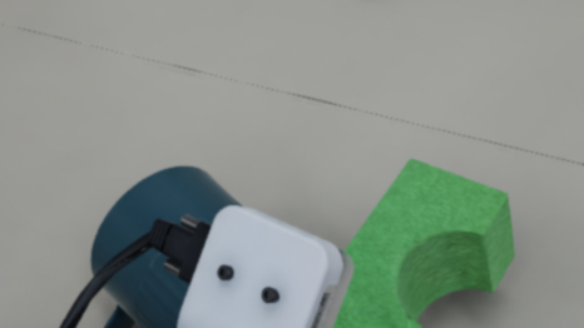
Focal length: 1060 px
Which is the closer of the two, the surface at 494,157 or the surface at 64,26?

The surface at 494,157.

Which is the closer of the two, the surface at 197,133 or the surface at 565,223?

The surface at 565,223.

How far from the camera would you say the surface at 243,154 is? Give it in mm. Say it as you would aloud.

Six hundred thirty-six millimetres.

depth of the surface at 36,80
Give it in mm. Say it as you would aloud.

Seven hundred twenty-five millimetres.

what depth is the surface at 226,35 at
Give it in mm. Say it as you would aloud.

Seven hundred six millimetres.

